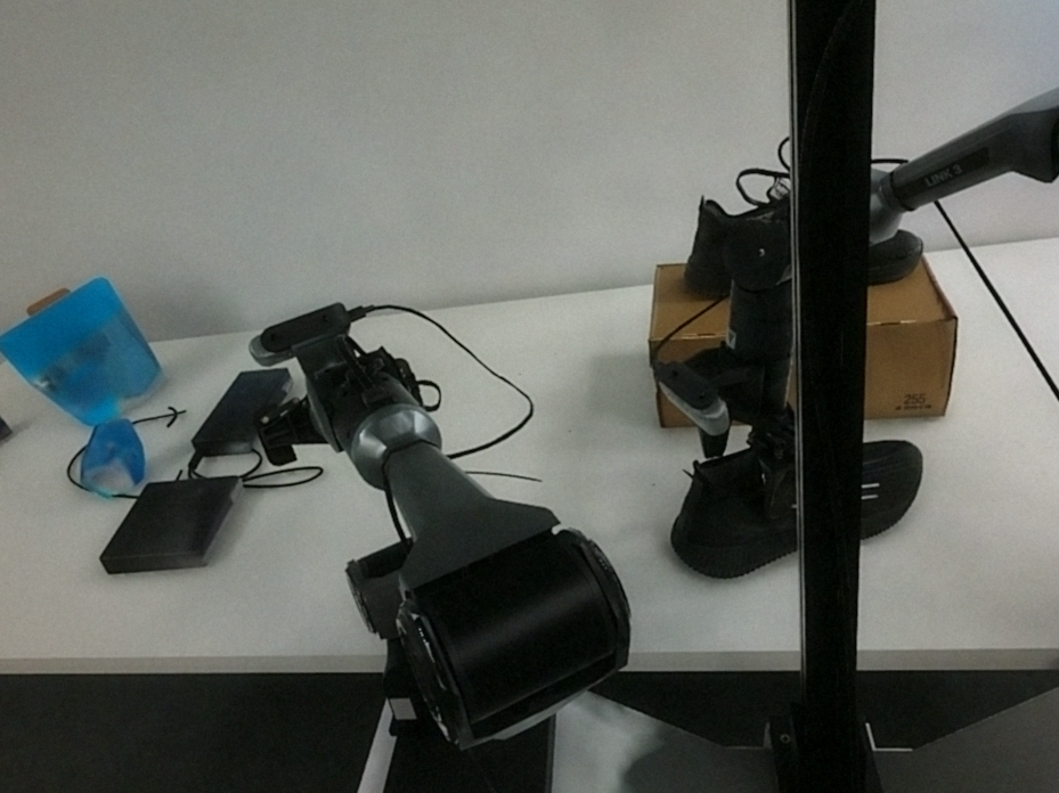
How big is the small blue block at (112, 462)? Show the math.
Real size ~ 10.4 cm
Edges: (112, 420), (112, 494)
Apparent size = 494 - 420 = 74 px
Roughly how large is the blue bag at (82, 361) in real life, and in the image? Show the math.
Real size ~ 20.0 cm
Edges: (48, 306), (115, 416)
Apparent size = sqrt((115 - 48)**2 + (416 - 306)**2) = 129 px
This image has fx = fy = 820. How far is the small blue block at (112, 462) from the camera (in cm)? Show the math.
Depth = focal length * real size / apparent size = 820 * 10.4 / 74 = 115.2 cm
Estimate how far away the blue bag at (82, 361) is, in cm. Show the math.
Depth = focal length * real size / apparent size = 820 * 20.0 / 129 = 127.1 cm
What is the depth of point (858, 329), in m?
0.394
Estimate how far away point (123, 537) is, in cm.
98.5
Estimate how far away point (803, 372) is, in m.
0.412
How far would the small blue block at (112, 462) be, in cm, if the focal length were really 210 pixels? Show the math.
Depth = focal length * real size / apparent size = 210 * 10.4 / 74 = 29.5 cm
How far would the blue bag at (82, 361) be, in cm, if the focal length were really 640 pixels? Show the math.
Depth = focal length * real size / apparent size = 640 * 20.0 / 129 = 99.2 cm
